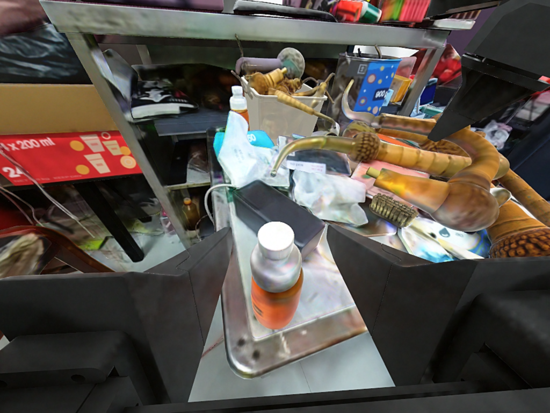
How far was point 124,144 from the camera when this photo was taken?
59.7 cm

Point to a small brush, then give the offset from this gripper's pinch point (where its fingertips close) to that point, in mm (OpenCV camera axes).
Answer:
(384, 208), offset (169, -14, 169)

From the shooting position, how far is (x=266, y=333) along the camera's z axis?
0.595 ft

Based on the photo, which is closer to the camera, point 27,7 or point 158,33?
point 158,33

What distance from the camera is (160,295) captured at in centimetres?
4.6

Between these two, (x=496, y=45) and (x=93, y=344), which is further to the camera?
(x=496, y=45)

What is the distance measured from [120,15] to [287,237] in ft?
1.792

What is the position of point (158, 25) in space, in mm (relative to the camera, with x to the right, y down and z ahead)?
(-238, -370, 368)

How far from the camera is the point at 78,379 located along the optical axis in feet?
0.116

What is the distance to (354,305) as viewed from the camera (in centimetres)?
20.2

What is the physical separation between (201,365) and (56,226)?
0.939 meters

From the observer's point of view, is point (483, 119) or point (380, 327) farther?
point (483, 119)

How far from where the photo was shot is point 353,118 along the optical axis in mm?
234

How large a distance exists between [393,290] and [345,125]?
533 mm

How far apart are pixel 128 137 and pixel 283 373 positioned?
0.911 m

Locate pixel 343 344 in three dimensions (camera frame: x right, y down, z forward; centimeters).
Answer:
(27.0, 54.6, 71.1)

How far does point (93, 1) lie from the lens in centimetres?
35.7

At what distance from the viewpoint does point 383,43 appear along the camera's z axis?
1.680ft
